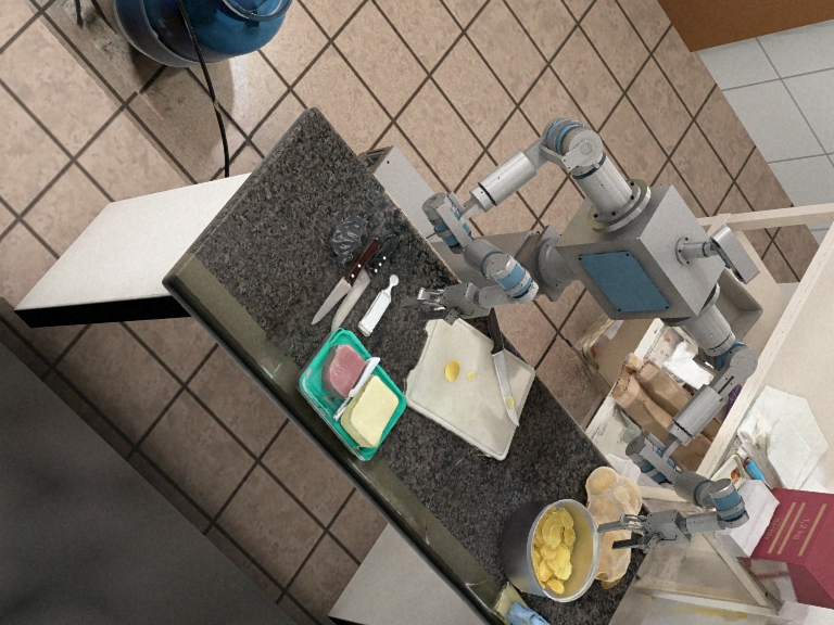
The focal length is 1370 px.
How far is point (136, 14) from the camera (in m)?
3.738
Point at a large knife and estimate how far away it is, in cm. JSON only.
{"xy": [495, 349], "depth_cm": 348.0}
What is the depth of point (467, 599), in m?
3.433
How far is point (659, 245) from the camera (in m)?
3.209
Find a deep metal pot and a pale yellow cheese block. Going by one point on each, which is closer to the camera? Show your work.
Deep metal pot: pixel (578, 584), depth ≈ 352.7 cm
Pale yellow cheese block: pixel (356, 422), depth ≈ 311.4 cm
Compare the depths: 311.4 < 352.7
Closer to the camera: pale yellow cheese block
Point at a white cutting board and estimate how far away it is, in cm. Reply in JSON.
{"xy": [474, 408], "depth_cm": 344.6}
